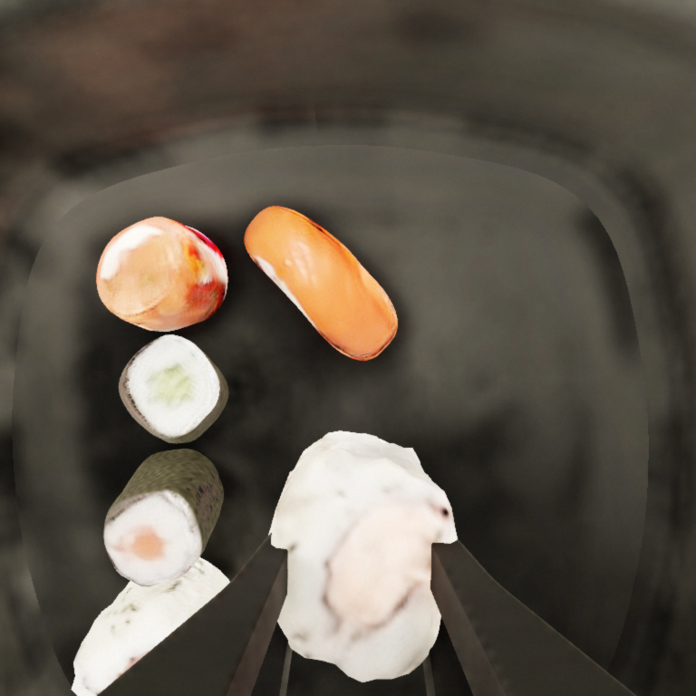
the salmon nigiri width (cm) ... 2.5
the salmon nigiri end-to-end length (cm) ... 6.4
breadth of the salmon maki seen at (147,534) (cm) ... 3.3
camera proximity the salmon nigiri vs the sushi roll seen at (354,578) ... sushi roll
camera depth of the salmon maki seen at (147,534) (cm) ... 14.6
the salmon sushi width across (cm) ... 4.2
